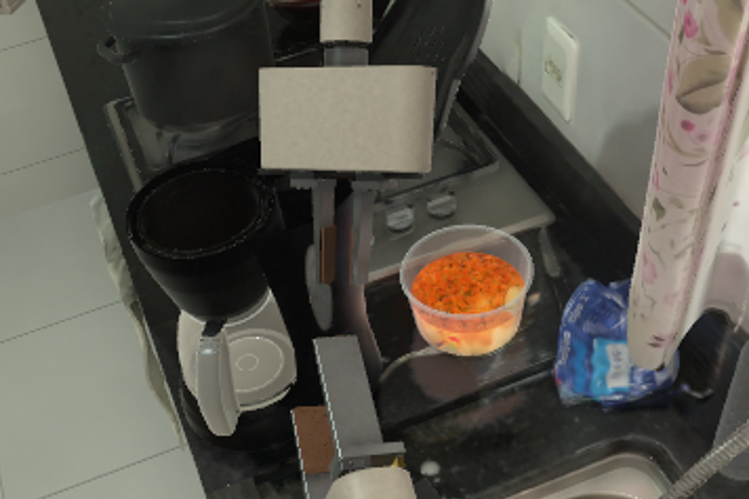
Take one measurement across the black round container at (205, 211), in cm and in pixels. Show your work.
True span ≈ 12.9 cm
Edge pixels: (138, 233), (260, 193)
Span in pixels = √((260 - 138)² + (233 - 193)²) = 128 px
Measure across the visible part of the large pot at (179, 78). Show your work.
True span ≈ 22.1 cm
Edge pixels: (130, 89), (273, 58)
Span in pixels = √((273 - 130)² + (89 - 58)²) = 146 px
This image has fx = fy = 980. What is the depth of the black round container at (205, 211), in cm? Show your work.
Depth = focal length × true span / span in pixels = 980 × 12.9 / 128 = 98.8 cm
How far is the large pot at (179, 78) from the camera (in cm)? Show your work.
Depth = focal length × true span / span in pixels = 980 × 22.1 / 146 = 148.3 cm
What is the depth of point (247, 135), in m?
1.565
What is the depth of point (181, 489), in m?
2.252
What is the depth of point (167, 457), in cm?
231.9
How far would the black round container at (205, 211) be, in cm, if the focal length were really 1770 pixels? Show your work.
Depth = focal length × true span / span in pixels = 1770 × 12.9 / 128 = 178.4 cm
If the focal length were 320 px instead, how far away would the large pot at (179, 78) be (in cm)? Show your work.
Depth = focal length × true span / span in pixels = 320 × 22.1 / 146 = 48.4 cm
